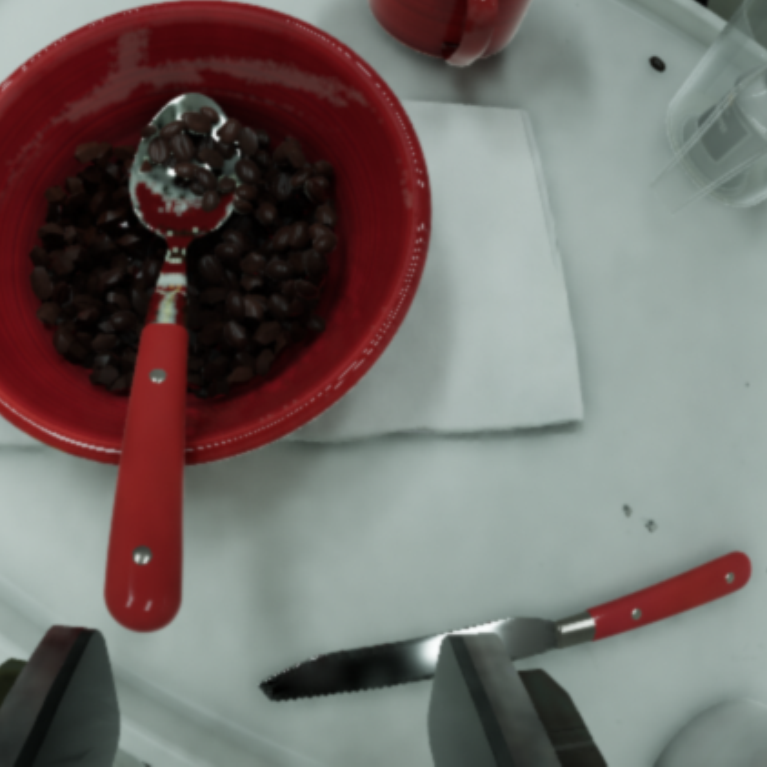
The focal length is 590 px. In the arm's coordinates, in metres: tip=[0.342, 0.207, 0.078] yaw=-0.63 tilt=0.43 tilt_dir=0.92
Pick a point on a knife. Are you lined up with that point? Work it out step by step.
Knife: at (364, 677)
Going straight down, the gripper lands at: (286, 561)
Error right in the picture ≈ 0.028 m
Error up in the picture ≈ -0.044 m
Picture right, in the arm's axes = (cos(yaw), sin(yaw)) = (cos(-0.63), sin(-0.63)) = (0.808, -0.589)
Picture up, in the arm's axes = (-sin(yaw), cos(yaw)) = (0.589, 0.808)
Move = error right × picture right + error up × picture up = 0.028 × (0.808, -0.589) + (-0.044) × (0.589, 0.808) = (-0.003, -0.052) m
Target = tip + move = (0.342, 0.207) + (-0.003, -0.052) = (0.339, 0.155) m
Distance to move = √((-0.003)² + (-0.052)²) = 0.052 m
Lined up (within 0.02 m)? 0.052 ≥ 0.02, so no
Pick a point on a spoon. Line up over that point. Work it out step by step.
Spoon: at (159, 398)
Going straight down, the gripper lands at: (286, 561)
Error right in the picture ≈ -0.032 m
Error up in the picture ≈ 0.049 m
Picture right, in the arm's axes = (cos(yaw), sin(yaw)) = (cos(-0.63), sin(-0.63)) = (0.808, -0.589)
Picture up, in the arm's axes = (-sin(yaw), cos(yaw)) = (0.589, 0.808)
Move = error right × picture right + error up × picture up = -0.032 × (0.808, -0.589) + 0.049 × (0.589, 0.808) = (0.003, 0.058) m
Target = tip + move = (0.342, 0.207) + (0.003, 0.058) = (0.345, 0.265) m
Distance to move = √(0.003² + 0.058²) = 0.058 m
Lined up already (within 0.02 m)? 0.058 ≥ 0.02, so no
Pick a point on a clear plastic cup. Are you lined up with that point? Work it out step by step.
Clear plastic cup: at (749, 122)
Going straight down, the gripper lands at: (286, 561)
Error right in the picture ≈ 0.173 m
Error up in the picture ≈ 0.147 m
Picture right, in the arm's axes = (cos(yaw), sin(yaw)) = (cos(-0.63), sin(-0.63)) = (0.808, -0.589)
Picture up, in the arm's axes = (-sin(yaw), cos(yaw)) = (0.589, 0.808)
Move = error right × picture right + error up × picture up = 0.173 × (0.808, -0.589) + 0.147 × (0.589, 0.808) = (0.226, 0.017) m
Target = tip + move = (0.342, 0.207) + (0.226, 0.017) = (0.568, 0.224) m
Distance to move = √(0.226² + 0.017²) = 0.227 m
Lined up (within 0.02 m)? 0.227 ≥ 0.02, so no
